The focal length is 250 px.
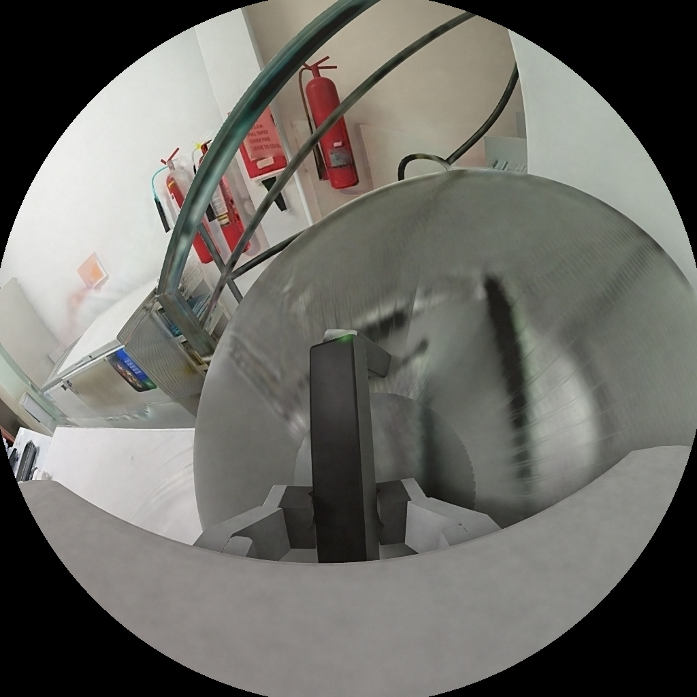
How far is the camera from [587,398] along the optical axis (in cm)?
6.2

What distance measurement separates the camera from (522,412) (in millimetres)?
75

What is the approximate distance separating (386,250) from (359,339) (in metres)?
0.080

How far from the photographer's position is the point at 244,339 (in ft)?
0.653

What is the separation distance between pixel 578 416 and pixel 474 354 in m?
0.052

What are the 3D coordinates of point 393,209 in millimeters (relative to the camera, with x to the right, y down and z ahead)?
(33, -101, 157)

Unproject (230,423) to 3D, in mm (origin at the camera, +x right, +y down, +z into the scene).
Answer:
(-91, 58, 169)

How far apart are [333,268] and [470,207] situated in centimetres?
9.8

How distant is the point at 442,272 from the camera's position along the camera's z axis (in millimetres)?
114

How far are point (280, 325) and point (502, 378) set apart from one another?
14.1 cm

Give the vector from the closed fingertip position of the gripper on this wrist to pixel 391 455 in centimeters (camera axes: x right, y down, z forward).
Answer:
(2.0, -1.0, 1.7)

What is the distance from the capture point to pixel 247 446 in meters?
0.150

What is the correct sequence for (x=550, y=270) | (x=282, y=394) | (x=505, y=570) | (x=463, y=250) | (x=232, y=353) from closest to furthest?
(x=505, y=570), (x=550, y=270), (x=463, y=250), (x=282, y=394), (x=232, y=353)

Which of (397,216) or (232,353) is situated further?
(232,353)

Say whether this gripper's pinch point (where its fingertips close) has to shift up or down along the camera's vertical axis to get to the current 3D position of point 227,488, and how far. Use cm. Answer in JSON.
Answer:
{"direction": "down", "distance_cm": 5.1}

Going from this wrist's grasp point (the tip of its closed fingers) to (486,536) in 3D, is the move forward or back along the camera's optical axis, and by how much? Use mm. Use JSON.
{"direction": "back", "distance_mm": 48}

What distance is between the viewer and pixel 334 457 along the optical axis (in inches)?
2.80

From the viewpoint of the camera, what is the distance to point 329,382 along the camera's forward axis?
3.18 inches

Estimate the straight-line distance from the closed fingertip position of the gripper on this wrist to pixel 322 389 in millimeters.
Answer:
42

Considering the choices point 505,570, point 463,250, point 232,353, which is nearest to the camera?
point 505,570

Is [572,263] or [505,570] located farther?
[572,263]

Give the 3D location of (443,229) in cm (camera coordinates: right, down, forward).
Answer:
(5.5, -6.9, 12.4)

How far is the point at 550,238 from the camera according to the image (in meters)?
0.089

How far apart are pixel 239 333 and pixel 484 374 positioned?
19.8cm

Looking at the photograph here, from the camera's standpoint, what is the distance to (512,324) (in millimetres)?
88

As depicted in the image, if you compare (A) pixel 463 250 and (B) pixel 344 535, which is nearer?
(B) pixel 344 535

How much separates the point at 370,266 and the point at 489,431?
0.109 meters
